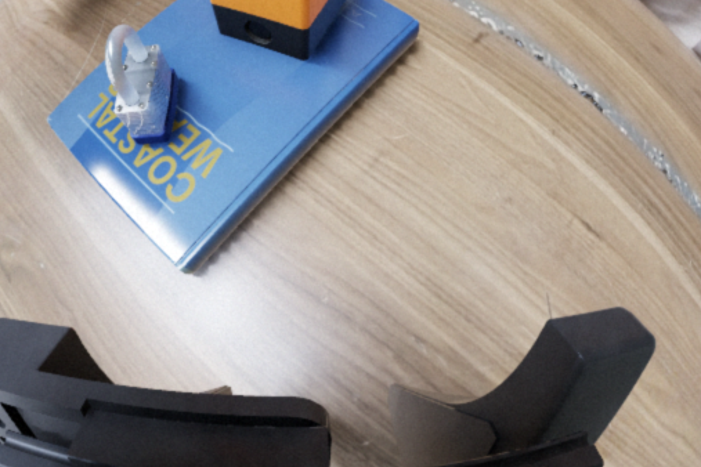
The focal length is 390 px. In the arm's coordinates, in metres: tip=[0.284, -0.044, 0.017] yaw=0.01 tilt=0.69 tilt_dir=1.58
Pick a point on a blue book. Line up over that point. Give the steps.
Blue book: pixel (209, 172)
Going straight down, the gripper lands at: (310, 375)
Gap right in the picture ≈ -0.058 m
Gap up in the picture ≈ 0.119 m
Picture right, in the arm's axes = (cos(yaw), sin(yaw)) = (cos(0.01), sin(0.01)) = (1.000, 0.010)
Picture up, in the arm's axes = (-sin(yaw), cos(yaw)) = (-0.010, 1.000)
Move = gap right · picture right + gap up · picture up = -0.058 · (1.000, 0.010) + 0.119 · (-0.010, 1.000) = (-0.059, 0.118) m
New position = tip + move = (0.284, -0.044) + (-0.059, 0.118) = (0.225, 0.074) m
Distance to move = √((-0.059)² + 0.118²) = 0.132 m
Lined up to begin with (within 0.02 m)? 0.132 ≥ 0.02, so no
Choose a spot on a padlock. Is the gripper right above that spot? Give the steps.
Padlock: pixel (154, 118)
Going straight down, the gripper lands at: (310, 375)
Gap right in the picture ≈ -0.086 m
Gap up in the picture ≈ 0.142 m
Picture right, in the arm's axes = (cos(yaw), sin(yaw)) = (cos(0.01), sin(0.01)) = (1.000, 0.010)
Picture up, in the arm's axes = (-sin(yaw), cos(yaw)) = (-0.010, 1.000)
Move = gap right · picture right + gap up · picture up = -0.086 · (1.000, 0.010) + 0.142 · (-0.010, 1.000) = (-0.087, 0.141) m
New position = tip + move = (0.284, -0.044) + (-0.087, 0.141) = (0.197, 0.097) m
Distance to move = √((-0.087)² + 0.141²) = 0.166 m
Lined up (within 0.02 m)? 0.166 ≥ 0.02, so no
